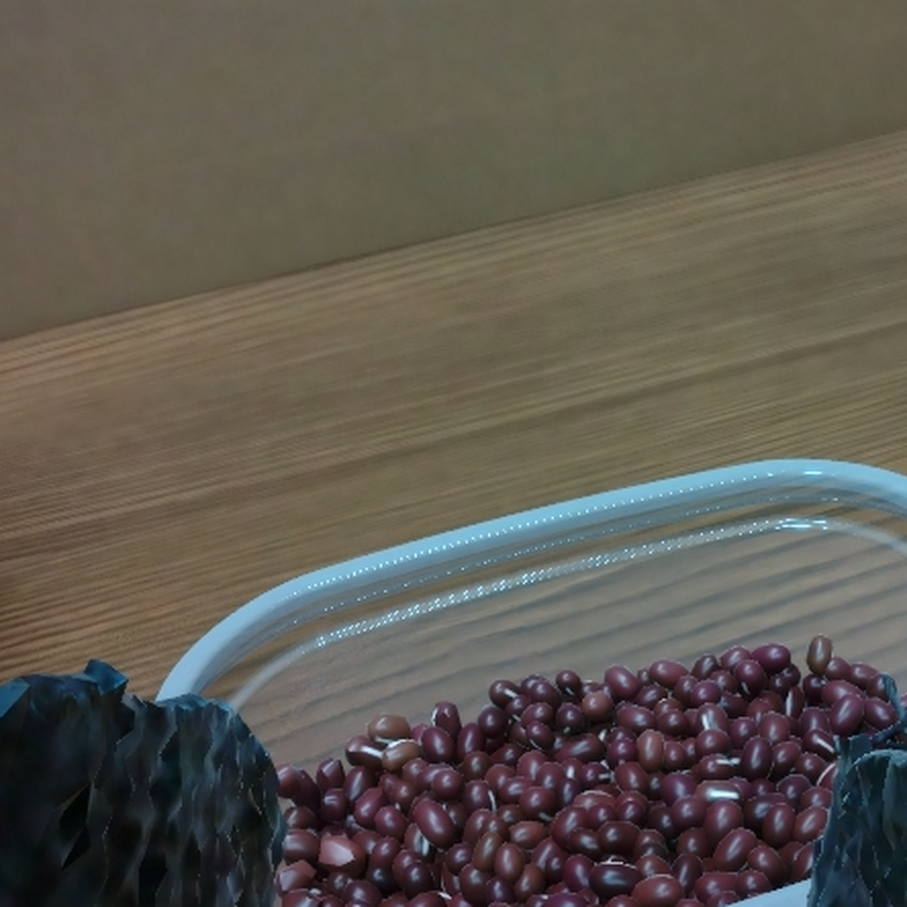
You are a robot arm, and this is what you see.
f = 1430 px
(1) What would it take, sideways and vertically, for the arm to point at the spot at <687, 301>? Answer in a sentence.
Solution: To point right at the spot at <687, 301>, I need to shift 1.1 inches right and 0.0 inches up.
(2) Ignoring left-right and up-down, how far ahead of the fingers along the gripper's pointing direction is the spot at <546, 493>? Answer in a sentence.
Solution: Only counting the approach direction, the spot at <546, 493> is forward of the fingertip plane by 13.0 inches.
(3) Forward distance along the approach axis, fingertips to the beans at <812, 683>? Answer in a sentence.
Solution: Looking down the gripper's axis, the fingertips are behind the beans at <812, 683> by 7.5 inches.
(4) How far is the fingertip position from the spot at <662, 711>? Answer in a sentence.
Solution: The straight-line distance between the gripper tips and the spot at <662, 711> is 7.5 inches.
(5) Is the gripper to the left of the beans at <812, 683> in the image? Reply YES or NO.
Solution: YES
(6) How far is it, along the gripper's heading, from the fingertips to the spot at <687, 301>? Answer in a sentence.
Solution: The fingertips would draw even with the spot at <687, 301> after a forward move of 17.4 inches.
